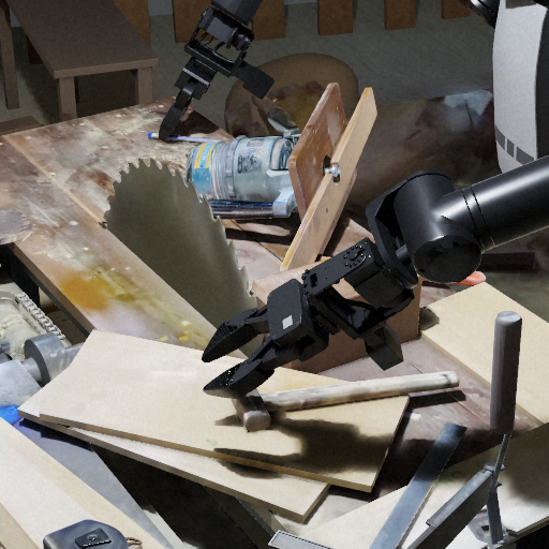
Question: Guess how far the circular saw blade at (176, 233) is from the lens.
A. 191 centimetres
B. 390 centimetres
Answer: A. 191 centimetres

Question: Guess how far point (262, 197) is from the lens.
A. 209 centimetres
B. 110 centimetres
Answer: A. 209 centimetres

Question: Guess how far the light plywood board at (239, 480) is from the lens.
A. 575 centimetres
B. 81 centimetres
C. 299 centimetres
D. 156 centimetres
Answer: D. 156 centimetres

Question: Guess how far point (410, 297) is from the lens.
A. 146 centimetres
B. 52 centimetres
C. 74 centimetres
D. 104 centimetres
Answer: A. 146 centimetres

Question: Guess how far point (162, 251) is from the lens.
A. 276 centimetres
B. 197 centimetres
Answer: B. 197 centimetres

